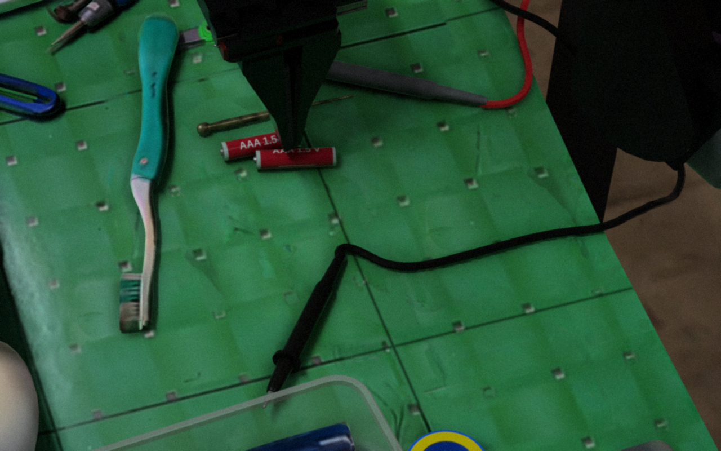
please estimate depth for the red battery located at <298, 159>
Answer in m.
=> The red battery located at <298, 159> sits about 1.4 m away.
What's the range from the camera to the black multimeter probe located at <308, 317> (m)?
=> 1.4 m or so.
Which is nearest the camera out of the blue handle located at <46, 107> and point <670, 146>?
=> Pretty sure it's point <670, 146>.
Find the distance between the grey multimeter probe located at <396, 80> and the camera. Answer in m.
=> It's 1.5 m away.
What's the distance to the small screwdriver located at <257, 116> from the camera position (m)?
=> Around 1.5 m.
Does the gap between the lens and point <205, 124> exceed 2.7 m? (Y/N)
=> N.
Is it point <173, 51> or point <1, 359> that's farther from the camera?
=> That would be point <173, 51>.
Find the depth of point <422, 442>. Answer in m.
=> Its depth is about 1.3 m.
